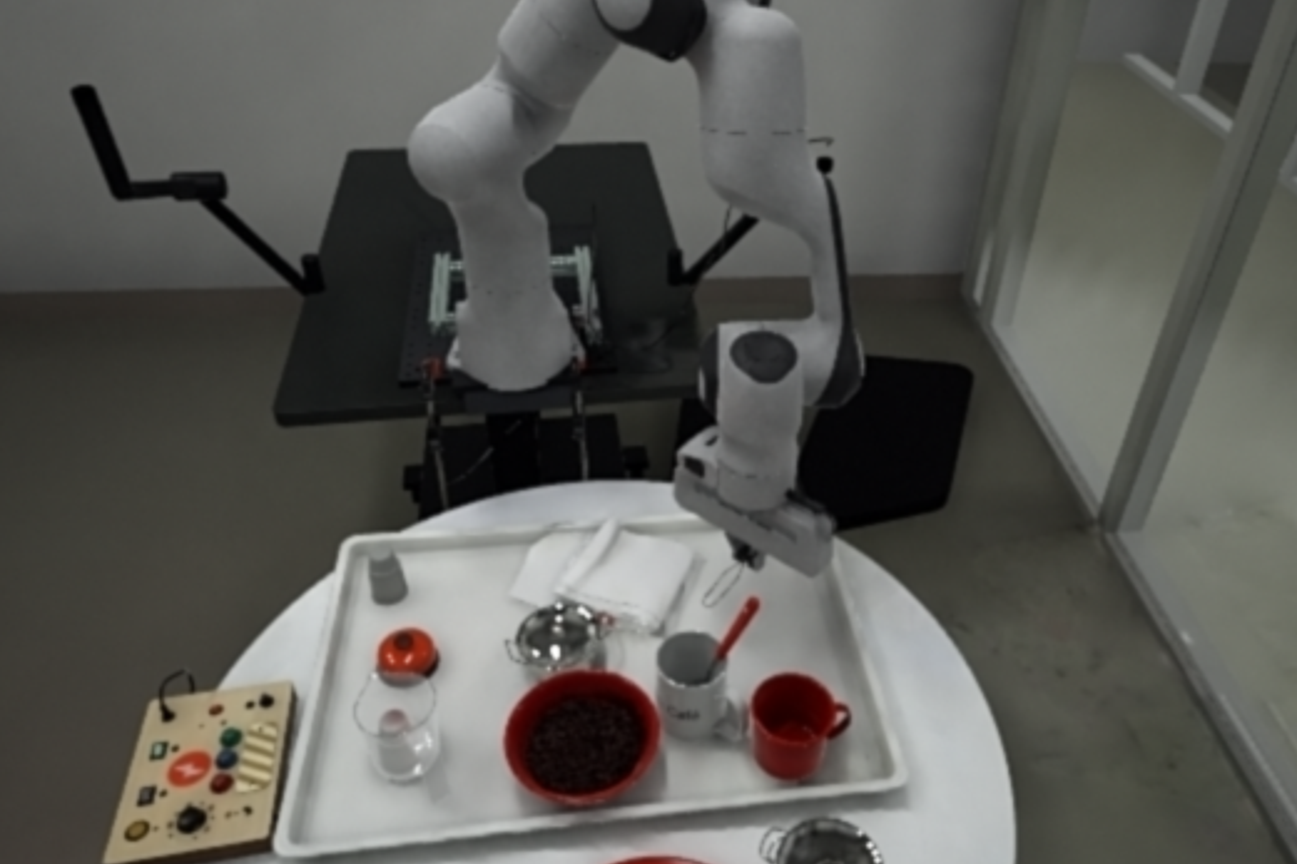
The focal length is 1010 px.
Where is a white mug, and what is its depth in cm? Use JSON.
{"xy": [670, 658], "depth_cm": 115.3}
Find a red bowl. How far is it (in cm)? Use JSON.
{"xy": [536, 705], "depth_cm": 111.5}
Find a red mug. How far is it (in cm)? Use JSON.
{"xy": [782, 715], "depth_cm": 115.5}
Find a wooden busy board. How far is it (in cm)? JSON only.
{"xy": [225, 745], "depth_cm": 107.3}
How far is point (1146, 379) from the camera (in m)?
2.265
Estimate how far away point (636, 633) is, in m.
1.255
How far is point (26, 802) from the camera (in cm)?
182.3
